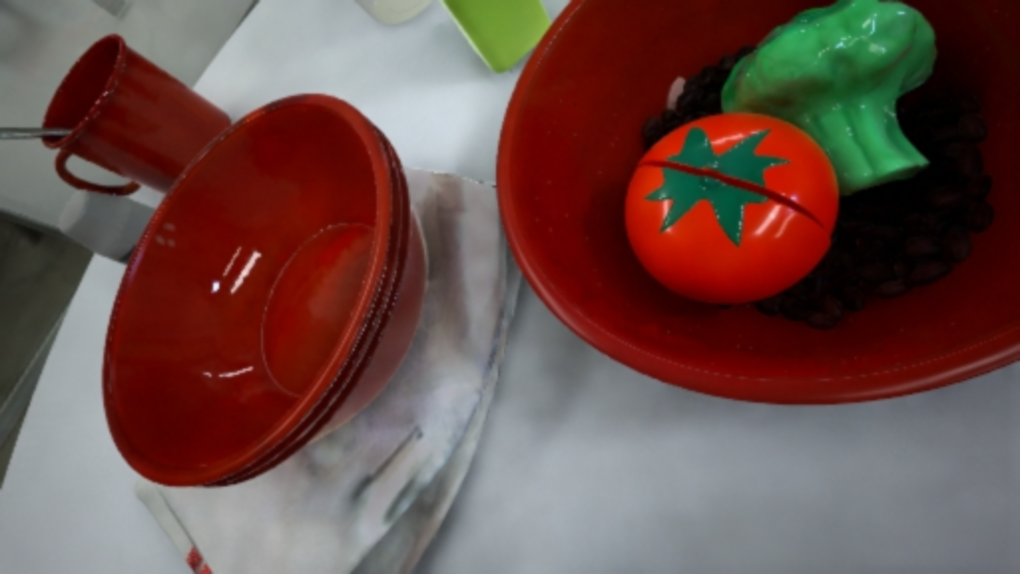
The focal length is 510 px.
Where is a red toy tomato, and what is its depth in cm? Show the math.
Pixel: (754, 166)
Endpoints: (673, 131), (838, 189)
Size in the image = sqrt((838 - 673)**2 + (189 - 131)**2) = 175 px
True size ~ 4.8 cm
Depth = focal length * true size / size in the image = 510 * 4.8 / 175 = 14.0 cm
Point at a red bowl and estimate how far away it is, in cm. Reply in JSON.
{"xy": [367, 385], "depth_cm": 18.5}
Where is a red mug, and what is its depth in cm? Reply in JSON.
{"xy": [130, 116], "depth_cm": 32.0}
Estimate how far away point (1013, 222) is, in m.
0.13
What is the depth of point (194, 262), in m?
0.26
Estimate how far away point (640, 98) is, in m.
0.20
